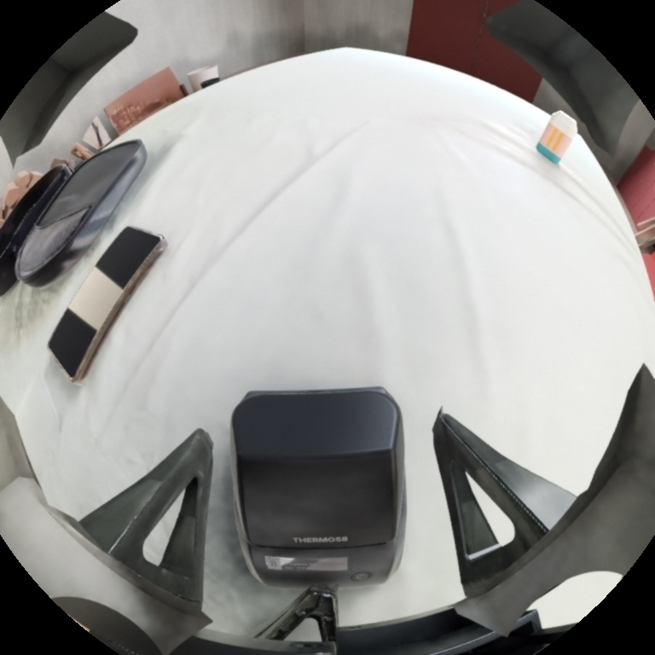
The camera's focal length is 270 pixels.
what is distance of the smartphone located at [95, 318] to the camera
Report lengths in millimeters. 181 millimeters.
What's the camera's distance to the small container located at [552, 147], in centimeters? 32.6 centimeters.
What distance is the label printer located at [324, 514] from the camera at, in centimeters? 9.2 centimeters.
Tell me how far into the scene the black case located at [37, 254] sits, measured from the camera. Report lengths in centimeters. 19.2 centimeters.
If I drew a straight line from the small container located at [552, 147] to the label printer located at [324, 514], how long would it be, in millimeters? 702 millimeters.
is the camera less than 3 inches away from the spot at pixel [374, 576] No.
